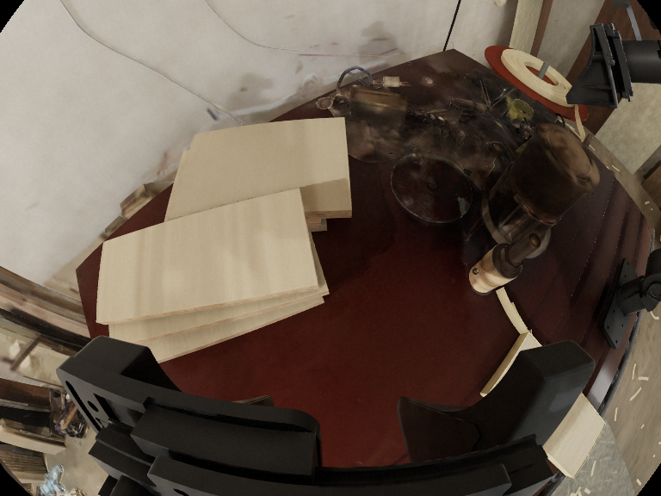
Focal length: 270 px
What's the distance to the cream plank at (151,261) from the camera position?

26.2 centimeters

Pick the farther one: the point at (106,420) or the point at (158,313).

the point at (158,313)

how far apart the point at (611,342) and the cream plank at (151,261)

71.9 centimeters

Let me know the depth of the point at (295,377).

31.9 centimeters

